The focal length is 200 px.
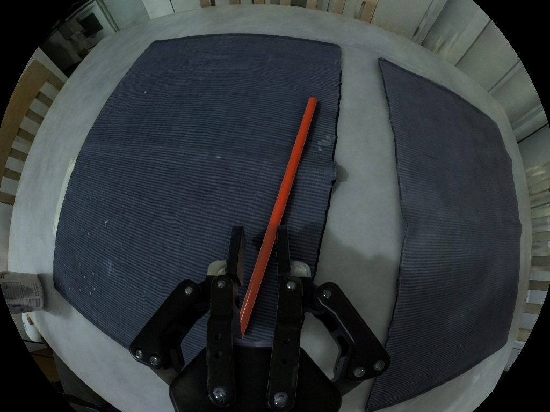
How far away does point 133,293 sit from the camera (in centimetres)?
14.1

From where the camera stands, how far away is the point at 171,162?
16.8 cm

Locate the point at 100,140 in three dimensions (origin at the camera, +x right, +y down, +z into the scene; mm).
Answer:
(-229, -85, 176)

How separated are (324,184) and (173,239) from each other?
13.6cm

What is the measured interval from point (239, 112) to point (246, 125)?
0.019 m

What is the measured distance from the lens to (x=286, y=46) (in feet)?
0.669

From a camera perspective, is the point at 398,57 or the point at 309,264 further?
the point at 398,57

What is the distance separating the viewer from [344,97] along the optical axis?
187 mm

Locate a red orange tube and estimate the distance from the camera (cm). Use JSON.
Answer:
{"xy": [255, 284], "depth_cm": 13.8}

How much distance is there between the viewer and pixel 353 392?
0.400 ft

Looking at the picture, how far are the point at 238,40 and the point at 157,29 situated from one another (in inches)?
9.52

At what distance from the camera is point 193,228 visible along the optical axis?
15.5 cm

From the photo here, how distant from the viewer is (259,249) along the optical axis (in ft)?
0.498

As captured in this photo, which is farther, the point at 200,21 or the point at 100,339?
the point at 200,21

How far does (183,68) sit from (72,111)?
10.54 inches

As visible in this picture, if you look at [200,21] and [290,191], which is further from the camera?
[200,21]

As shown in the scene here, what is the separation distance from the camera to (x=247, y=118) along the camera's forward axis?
177 mm

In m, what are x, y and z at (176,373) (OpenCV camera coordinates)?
(-0.050, 0.085, 0.065)
